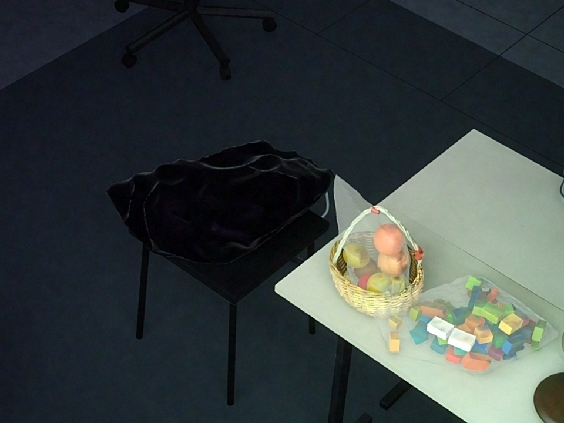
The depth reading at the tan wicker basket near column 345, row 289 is 2.8 m.
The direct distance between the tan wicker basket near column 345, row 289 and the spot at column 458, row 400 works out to 0.3 m.
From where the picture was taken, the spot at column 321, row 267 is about 2.9 m away.
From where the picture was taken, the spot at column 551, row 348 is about 2.8 m away.
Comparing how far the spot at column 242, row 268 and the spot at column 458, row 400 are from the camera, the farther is the spot at column 242, row 268.
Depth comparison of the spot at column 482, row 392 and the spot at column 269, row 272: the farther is the spot at column 269, row 272.
